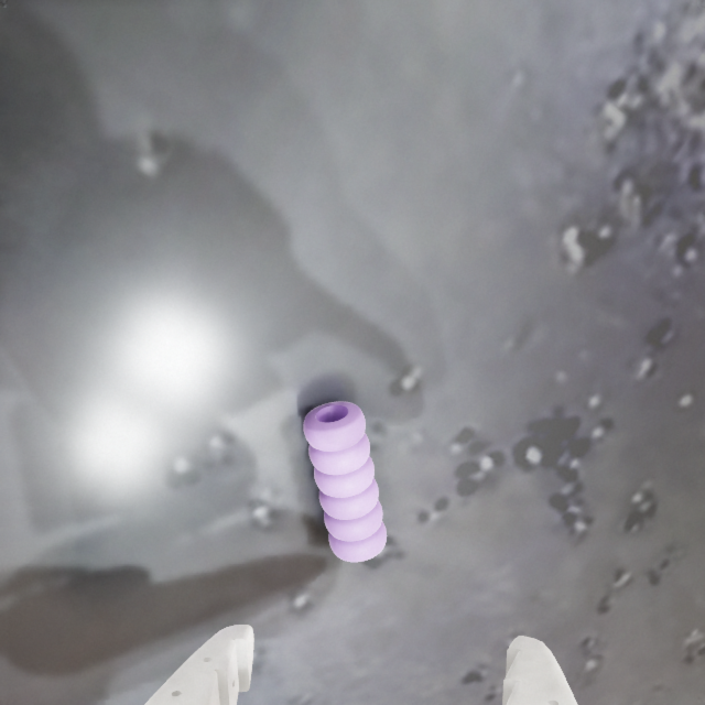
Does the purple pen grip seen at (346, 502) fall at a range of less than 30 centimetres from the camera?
yes
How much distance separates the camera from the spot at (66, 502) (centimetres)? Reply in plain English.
Roughly 18.2 centimetres.
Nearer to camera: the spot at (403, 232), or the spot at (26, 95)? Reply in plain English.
The spot at (26, 95), by the look of it.
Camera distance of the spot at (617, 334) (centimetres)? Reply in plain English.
It's 20.9 centimetres away.
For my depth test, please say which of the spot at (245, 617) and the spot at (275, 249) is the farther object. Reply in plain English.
The spot at (245, 617) lies farther out.
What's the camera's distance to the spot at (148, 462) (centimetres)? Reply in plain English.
Roughly 18.4 centimetres from the viewpoint.
